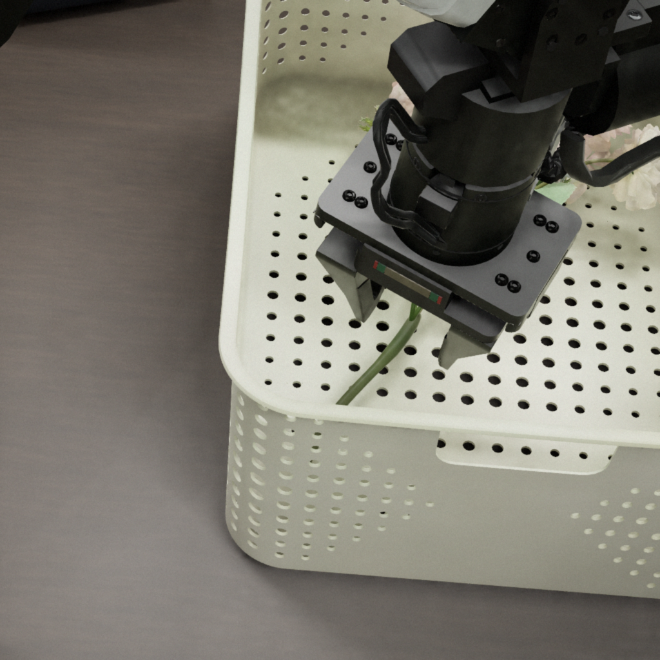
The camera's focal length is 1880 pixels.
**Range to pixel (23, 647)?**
Approx. 82.6 centimeters.

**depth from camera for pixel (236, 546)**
Approx. 87.3 centimeters.

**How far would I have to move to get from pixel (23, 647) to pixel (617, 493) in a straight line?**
Approx. 26.8 centimeters.

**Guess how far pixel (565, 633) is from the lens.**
Approx. 86.3 centimeters.

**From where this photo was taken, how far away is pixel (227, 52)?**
Approx. 108.8 centimeters.

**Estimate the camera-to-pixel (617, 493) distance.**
Approx. 79.4 centimeters.

